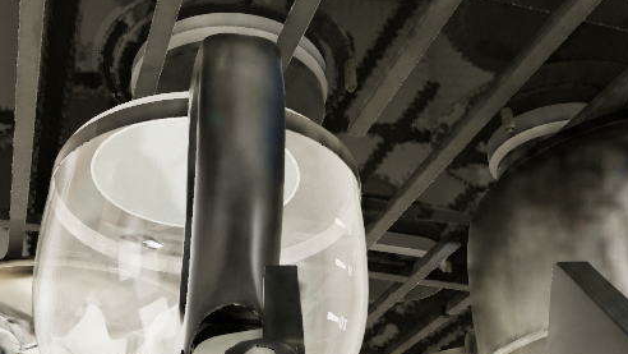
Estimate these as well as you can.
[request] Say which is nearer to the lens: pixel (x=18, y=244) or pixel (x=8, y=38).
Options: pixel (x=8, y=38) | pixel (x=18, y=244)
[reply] pixel (x=8, y=38)
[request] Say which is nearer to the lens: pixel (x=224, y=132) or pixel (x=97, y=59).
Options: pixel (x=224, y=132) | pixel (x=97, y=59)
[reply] pixel (x=224, y=132)
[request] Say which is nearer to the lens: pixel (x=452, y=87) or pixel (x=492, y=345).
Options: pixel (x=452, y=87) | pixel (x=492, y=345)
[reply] pixel (x=492, y=345)
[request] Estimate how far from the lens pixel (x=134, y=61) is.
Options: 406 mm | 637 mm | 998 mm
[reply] 406 mm
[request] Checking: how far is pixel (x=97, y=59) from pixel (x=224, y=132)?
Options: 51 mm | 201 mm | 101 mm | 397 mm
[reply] 201 mm
